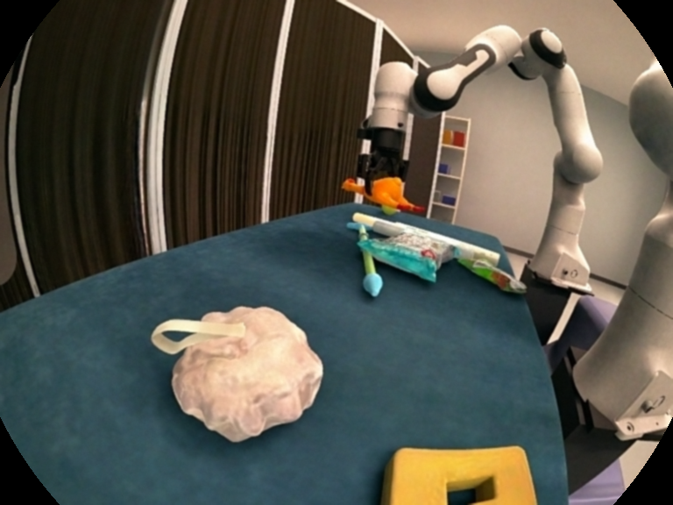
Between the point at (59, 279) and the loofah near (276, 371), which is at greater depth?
The point at (59, 279).

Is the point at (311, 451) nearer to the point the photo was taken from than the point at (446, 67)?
Yes.

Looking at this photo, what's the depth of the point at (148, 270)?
38.8 cm.

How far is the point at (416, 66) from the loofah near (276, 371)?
187.5 cm.

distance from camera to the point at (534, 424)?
16.9 cm.

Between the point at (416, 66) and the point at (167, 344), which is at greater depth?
The point at (416, 66).

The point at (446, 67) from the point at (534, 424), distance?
60.8 cm.

